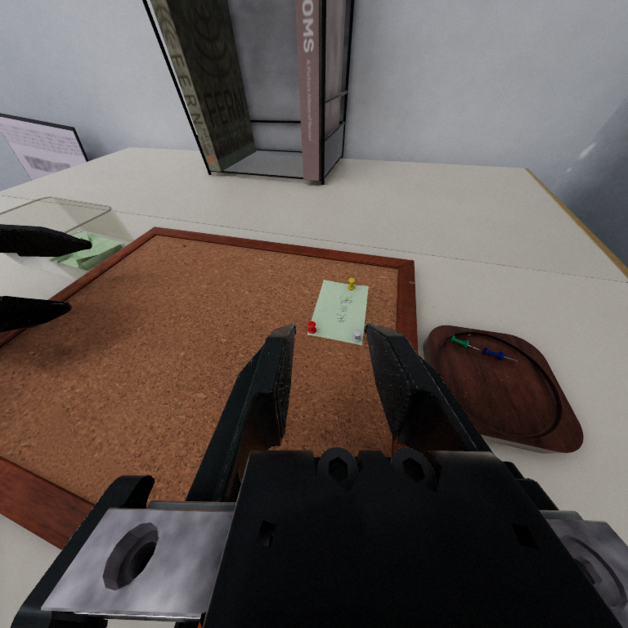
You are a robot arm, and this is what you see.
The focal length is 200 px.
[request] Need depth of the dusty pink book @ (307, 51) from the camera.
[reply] 30.4 centimeters or so.
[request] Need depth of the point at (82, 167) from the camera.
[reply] 58.2 centimeters or so.
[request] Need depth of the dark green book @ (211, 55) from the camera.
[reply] 39.5 centimeters or so.
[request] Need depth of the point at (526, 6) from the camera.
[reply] 32.9 centimeters or so.
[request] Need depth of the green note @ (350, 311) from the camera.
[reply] 19.9 centimeters or so.
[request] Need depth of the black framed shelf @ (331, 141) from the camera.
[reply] 43.1 centimeters or so.
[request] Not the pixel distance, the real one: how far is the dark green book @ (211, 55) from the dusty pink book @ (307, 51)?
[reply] They're about 24.5 centimeters apart.
